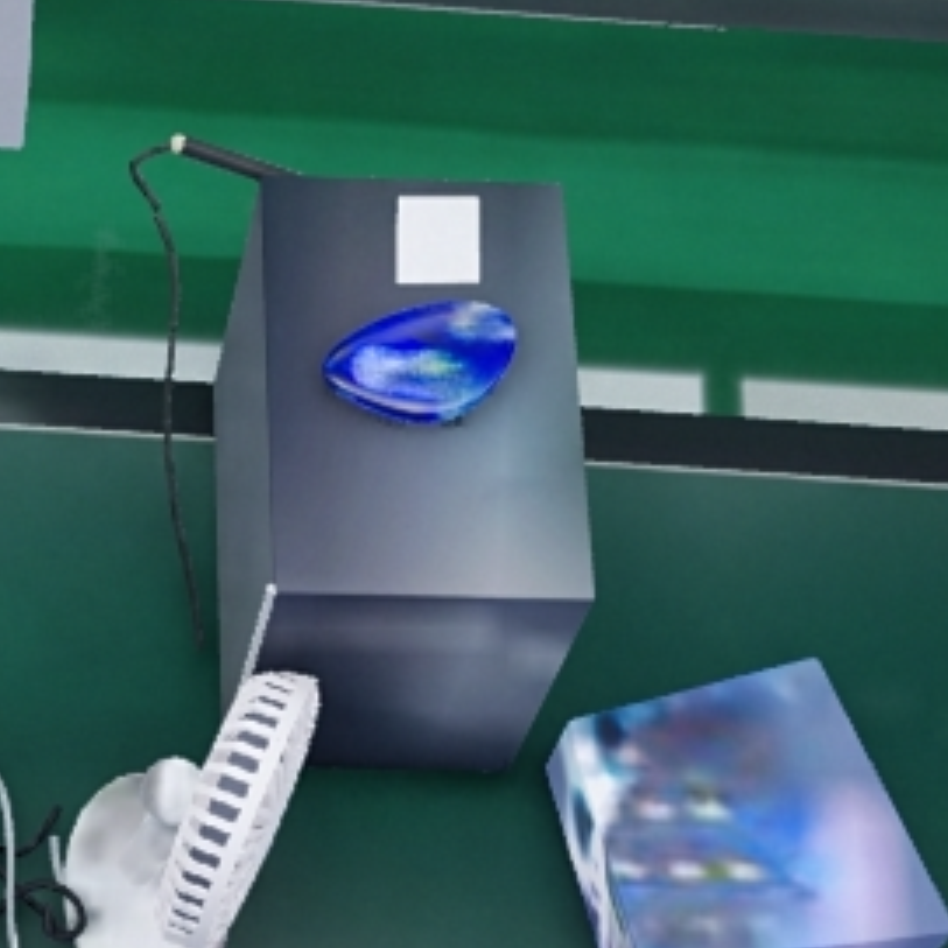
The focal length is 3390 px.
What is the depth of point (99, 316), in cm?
216.9
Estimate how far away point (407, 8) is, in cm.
229.3
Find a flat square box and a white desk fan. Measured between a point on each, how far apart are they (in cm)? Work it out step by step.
Flat square box: at (760, 848), depth ~ 196.2 cm
White desk fan: at (141, 830), depth ~ 194.7 cm
Offset across the image ~ 35.9 cm
Depth offset = 196.2 - 194.7 = 1.5 cm
Total distance = sqrt(offset across the image**2 + depth offset**2) = sqrt(35.9**2 + 1.5**2) = 35.9 cm
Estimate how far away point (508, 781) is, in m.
2.04
